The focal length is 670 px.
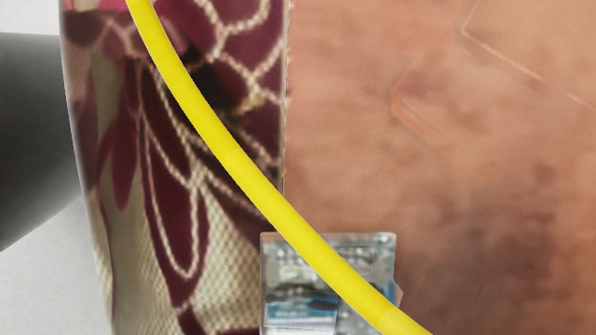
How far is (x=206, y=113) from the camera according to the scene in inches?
5.04

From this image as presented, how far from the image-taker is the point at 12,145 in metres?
0.312

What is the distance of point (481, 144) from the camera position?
7.41 inches

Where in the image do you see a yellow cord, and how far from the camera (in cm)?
(393, 318), 10.5 cm

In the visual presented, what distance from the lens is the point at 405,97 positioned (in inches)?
7.32

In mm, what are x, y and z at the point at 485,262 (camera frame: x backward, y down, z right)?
(-194, 27, 54)

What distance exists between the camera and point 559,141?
0.188m

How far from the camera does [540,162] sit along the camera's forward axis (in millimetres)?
189

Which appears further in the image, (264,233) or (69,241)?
(69,241)

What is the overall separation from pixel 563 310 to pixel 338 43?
0.102 metres

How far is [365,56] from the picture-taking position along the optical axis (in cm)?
18.4

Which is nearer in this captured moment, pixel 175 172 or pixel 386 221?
pixel 386 221

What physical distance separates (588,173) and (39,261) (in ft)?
1.759

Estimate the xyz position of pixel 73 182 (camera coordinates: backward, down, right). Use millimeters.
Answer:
(-409, 9, -137)

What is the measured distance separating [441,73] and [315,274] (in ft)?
0.218

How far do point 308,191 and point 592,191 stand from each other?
0.080 metres

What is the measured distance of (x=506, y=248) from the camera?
0.193m

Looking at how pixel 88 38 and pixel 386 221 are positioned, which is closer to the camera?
pixel 386 221
